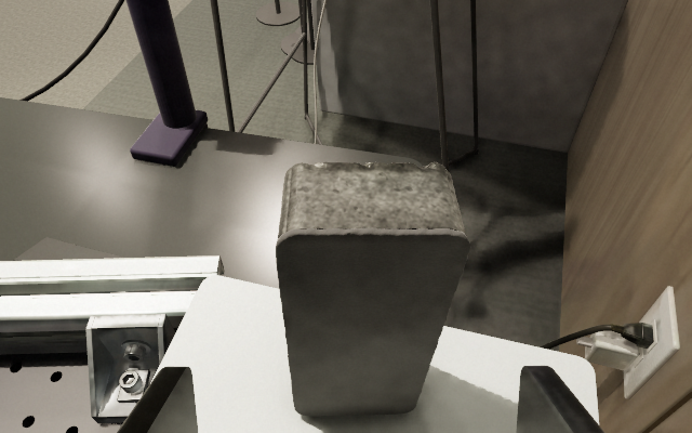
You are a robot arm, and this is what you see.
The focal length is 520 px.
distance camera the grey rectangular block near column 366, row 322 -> about 0.167 m
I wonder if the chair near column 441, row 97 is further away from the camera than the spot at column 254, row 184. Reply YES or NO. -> YES
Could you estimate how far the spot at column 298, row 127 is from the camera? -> about 1.597 m
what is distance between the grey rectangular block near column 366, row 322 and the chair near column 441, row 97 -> about 0.789 m
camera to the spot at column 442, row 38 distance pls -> about 1.336 m
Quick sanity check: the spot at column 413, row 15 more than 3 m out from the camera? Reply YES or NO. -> NO
